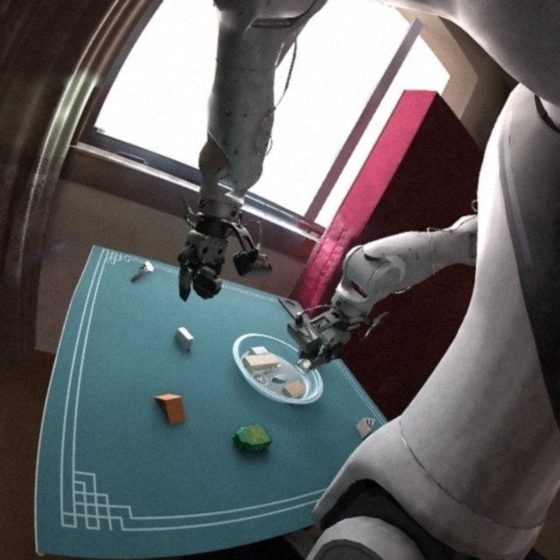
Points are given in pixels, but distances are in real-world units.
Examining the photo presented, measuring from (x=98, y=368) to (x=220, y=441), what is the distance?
0.779 ft

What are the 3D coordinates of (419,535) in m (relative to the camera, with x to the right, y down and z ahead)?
(0.130, 0.238, 0.173)

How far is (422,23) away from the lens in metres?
1.022

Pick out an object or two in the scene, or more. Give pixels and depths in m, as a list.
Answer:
- green case [255, 436]: 0.441 m
- orange triangle block [171, 409]: 0.404 m
- light wooden block [251, 363]: 0.601 m

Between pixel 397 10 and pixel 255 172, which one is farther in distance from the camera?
pixel 397 10

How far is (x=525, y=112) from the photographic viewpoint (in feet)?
0.499

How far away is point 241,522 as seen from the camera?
29.7cm

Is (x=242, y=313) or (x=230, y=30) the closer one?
(x=230, y=30)

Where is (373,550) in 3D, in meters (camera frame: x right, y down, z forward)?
(0.084, 0.244, 0.171)

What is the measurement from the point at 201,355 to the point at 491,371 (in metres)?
0.540

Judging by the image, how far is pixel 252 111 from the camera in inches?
13.29

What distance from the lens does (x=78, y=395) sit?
13.43 inches

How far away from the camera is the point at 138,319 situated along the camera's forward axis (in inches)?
22.90

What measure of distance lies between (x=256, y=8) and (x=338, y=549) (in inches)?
21.15

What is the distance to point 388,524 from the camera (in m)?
0.196

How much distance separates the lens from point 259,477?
1.266 ft

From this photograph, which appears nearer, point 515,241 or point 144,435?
point 515,241

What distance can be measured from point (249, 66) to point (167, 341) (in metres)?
0.523
